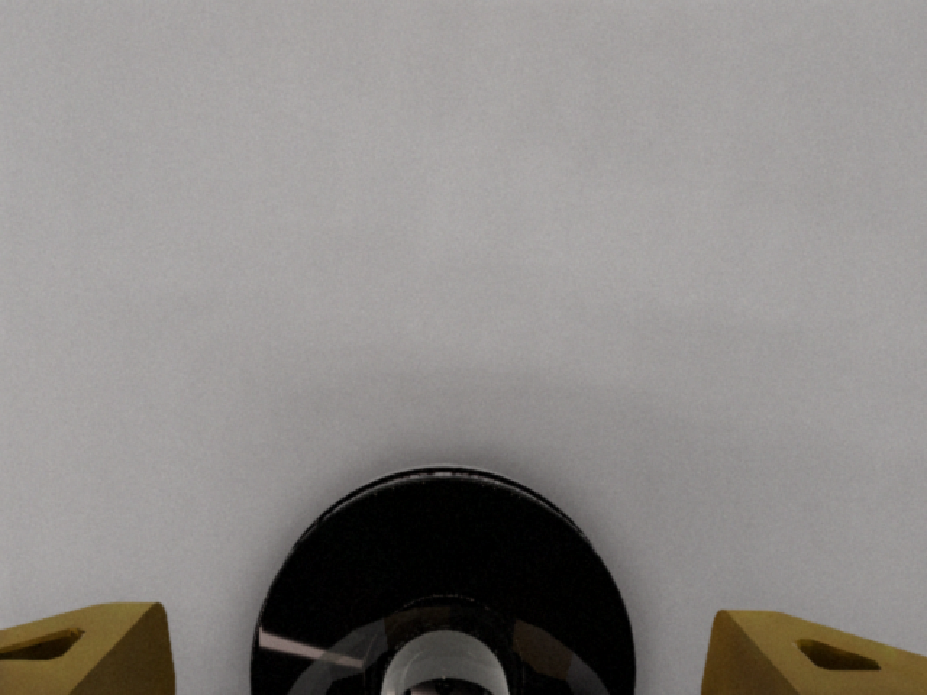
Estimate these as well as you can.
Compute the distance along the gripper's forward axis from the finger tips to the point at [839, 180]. 8.0 centimeters
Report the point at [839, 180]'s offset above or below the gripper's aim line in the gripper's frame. Up 2.1 centimeters
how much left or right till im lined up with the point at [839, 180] Right 6.4 centimeters
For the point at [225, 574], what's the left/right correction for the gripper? Left 3.3 centimeters
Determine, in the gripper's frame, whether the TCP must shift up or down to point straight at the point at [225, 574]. Down
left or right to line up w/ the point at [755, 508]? Right
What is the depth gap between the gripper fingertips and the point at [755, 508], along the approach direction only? 5.2 centimeters
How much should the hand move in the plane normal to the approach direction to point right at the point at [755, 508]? Right 4.9 centimeters / down 2.3 centimeters
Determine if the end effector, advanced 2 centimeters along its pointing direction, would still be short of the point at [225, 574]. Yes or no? Yes
